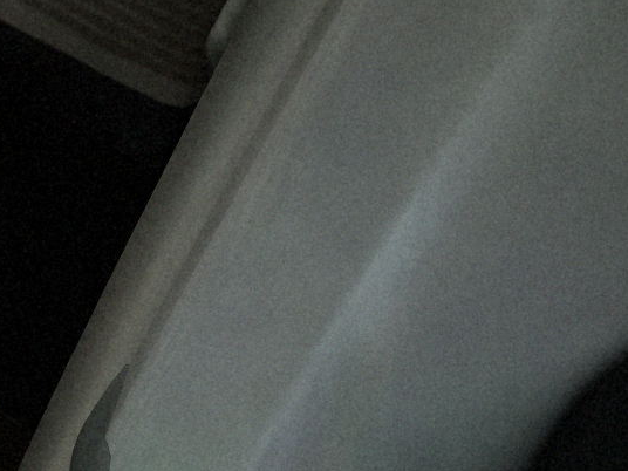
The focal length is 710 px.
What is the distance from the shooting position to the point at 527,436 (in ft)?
0.655

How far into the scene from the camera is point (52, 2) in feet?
0.672

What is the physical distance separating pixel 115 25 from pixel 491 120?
4.57 inches

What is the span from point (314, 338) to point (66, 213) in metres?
0.187

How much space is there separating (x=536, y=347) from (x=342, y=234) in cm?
6.3

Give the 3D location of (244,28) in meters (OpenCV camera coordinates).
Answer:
(-0.016, -0.048, 0.165)

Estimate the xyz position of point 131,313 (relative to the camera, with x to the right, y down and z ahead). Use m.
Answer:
(-0.046, 0.020, 0.177)

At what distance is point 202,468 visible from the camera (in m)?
0.187

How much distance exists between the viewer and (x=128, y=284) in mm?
178

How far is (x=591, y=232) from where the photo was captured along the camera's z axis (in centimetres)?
18.3

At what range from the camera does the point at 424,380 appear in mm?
192

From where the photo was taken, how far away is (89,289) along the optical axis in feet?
1.092

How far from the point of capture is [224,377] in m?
0.180

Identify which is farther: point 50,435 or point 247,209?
point 50,435

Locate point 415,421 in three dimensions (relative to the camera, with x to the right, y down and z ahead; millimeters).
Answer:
(27, 51, 195)

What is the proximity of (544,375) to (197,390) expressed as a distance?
0.093 meters

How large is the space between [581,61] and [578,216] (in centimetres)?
3.8

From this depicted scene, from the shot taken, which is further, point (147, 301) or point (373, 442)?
point (373, 442)

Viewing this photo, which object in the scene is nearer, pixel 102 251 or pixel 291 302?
pixel 291 302

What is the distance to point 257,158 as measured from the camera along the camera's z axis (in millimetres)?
165

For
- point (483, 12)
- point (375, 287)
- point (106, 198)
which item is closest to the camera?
point (483, 12)

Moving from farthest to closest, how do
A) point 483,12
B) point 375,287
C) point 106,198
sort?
point 106,198, point 375,287, point 483,12

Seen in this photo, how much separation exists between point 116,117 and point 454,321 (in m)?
0.133
